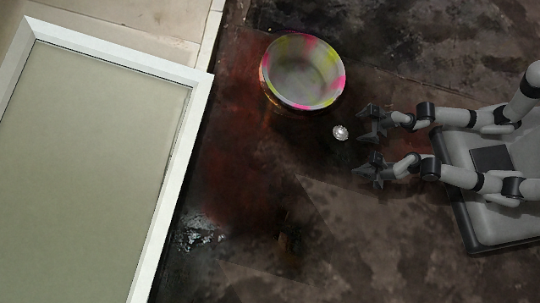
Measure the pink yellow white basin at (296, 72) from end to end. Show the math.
True span ~ 31.6 cm
Opposite edges: (262, 71), (345, 71)
Span in pixels = 345 - 262 = 83 px
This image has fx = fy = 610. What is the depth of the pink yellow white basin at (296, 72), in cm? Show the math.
Depth = focal length * true span / span in pixels = 610 * 31.6 / 83 = 232.2 cm
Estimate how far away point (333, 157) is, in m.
2.244
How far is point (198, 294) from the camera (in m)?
1.992
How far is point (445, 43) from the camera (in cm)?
250.7
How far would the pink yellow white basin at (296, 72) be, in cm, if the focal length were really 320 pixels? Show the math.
Depth = focal length * true span / span in pixels = 320 * 31.6 / 83 = 121.8 cm
